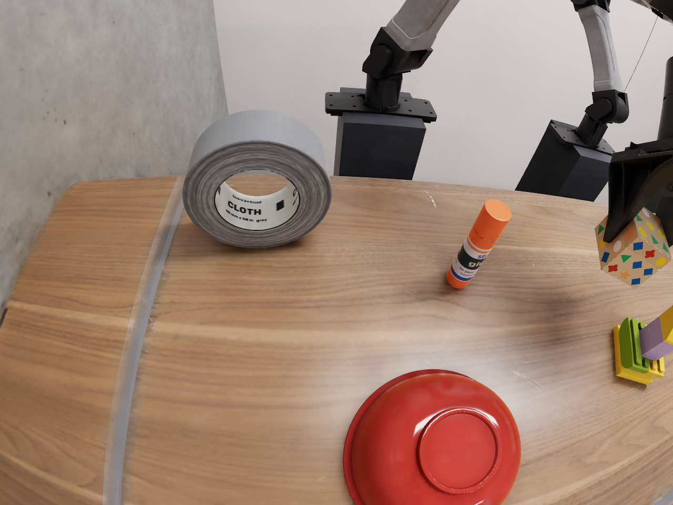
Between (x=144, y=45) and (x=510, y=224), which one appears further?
(x=144, y=45)

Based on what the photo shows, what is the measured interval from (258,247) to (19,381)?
316 mm

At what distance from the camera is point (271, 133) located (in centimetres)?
24.6

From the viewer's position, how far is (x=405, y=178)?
2.003 feet

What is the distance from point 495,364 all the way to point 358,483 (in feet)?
0.549

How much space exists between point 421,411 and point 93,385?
11.34 inches

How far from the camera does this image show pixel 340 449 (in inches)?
9.12

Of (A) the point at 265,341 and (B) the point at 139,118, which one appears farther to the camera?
(B) the point at 139,118

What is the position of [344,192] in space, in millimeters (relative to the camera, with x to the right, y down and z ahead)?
(9, -73, 405)

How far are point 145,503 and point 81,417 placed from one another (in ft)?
0.327

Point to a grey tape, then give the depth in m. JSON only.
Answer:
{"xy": [234, 148], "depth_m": 0.240}

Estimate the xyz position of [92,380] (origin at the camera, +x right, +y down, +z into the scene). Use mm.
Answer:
(-230, 121, 239)

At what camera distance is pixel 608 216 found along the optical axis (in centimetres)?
24.7

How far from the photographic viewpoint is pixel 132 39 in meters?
0.484

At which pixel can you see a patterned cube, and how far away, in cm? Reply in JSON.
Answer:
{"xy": [632, 267], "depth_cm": 22.6}

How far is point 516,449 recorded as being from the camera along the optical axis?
19.3 centimetres

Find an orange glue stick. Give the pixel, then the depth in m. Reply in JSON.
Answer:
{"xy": [470, 259], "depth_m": 0.291}

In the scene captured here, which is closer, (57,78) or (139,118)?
(57,78)

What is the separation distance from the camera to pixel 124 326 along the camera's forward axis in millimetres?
277

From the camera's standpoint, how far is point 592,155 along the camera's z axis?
555 millimetres
